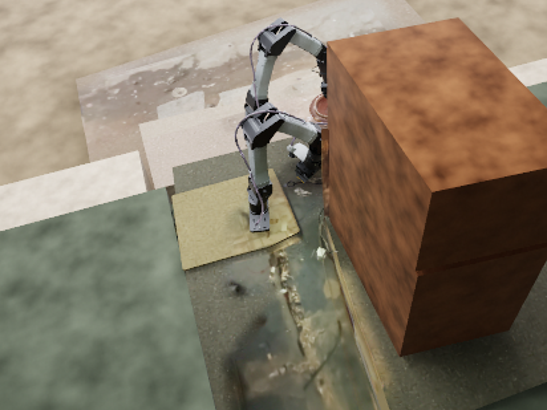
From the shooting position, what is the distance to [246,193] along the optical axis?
2368 mm

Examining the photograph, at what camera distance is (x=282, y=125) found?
6.605 ft

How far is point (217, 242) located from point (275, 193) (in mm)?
288

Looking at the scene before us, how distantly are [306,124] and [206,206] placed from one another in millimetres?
505

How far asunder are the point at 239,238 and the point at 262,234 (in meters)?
0.08

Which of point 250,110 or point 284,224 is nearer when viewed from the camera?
point 284,224

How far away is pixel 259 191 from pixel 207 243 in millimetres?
259

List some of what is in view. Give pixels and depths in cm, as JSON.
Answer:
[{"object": "tan cardboard sheet", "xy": [207, 232], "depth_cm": 227.2}]

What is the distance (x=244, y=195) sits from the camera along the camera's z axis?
2.36 meters

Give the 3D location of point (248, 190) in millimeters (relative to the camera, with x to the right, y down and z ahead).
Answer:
(-86, -51, 2266)

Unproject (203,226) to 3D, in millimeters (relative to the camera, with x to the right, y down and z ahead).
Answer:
(-246, 75, 2291)

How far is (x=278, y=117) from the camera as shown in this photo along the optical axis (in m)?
1.98

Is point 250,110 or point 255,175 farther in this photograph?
point 250,110

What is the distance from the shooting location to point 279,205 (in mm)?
2318

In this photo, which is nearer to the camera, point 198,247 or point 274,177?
point 198,247

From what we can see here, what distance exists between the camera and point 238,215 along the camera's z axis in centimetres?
230.6

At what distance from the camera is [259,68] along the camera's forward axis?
2404 millimetres

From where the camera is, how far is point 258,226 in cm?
225.3
